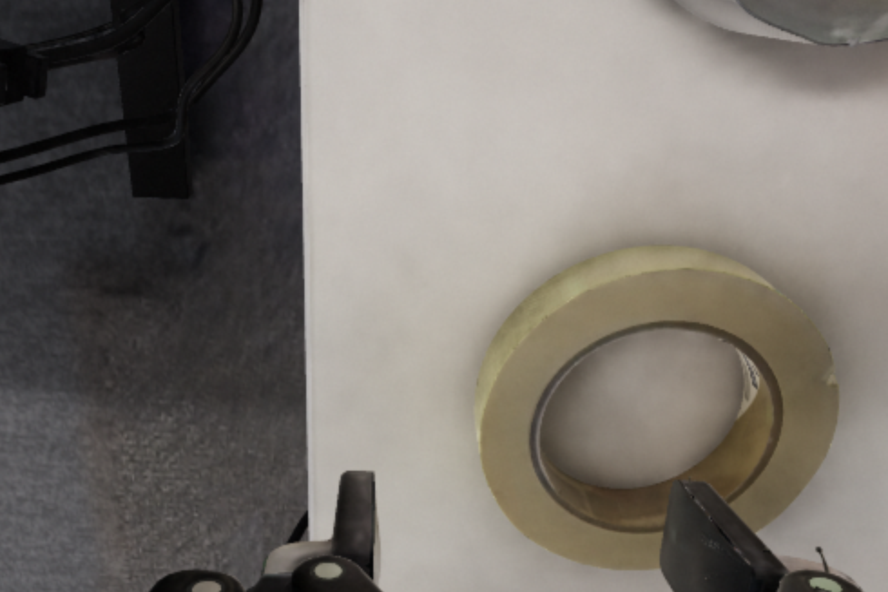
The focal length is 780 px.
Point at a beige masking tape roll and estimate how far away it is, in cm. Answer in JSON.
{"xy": [595, 531], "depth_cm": 28.1}
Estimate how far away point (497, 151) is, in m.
0.246
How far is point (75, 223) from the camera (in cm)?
102.4
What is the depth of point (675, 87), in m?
0.235
